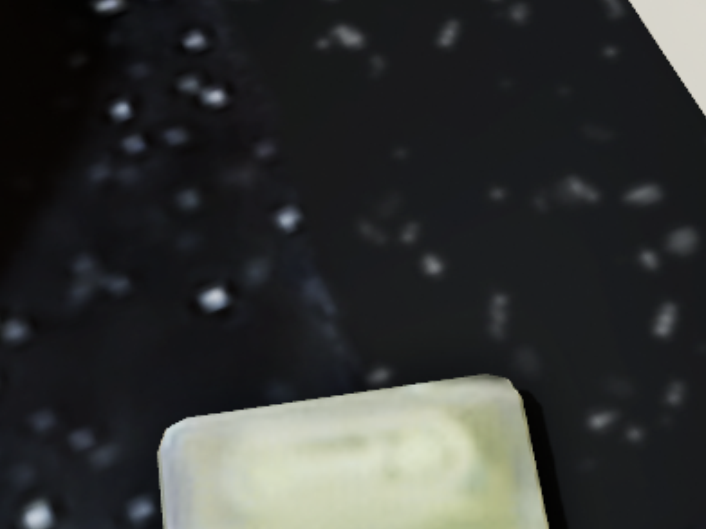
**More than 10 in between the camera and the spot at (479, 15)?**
no

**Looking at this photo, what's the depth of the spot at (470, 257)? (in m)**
0.173 m

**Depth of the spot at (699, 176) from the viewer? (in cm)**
17.7 cm

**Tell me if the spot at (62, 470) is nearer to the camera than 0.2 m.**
yes

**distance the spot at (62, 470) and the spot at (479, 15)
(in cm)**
6.9 cm

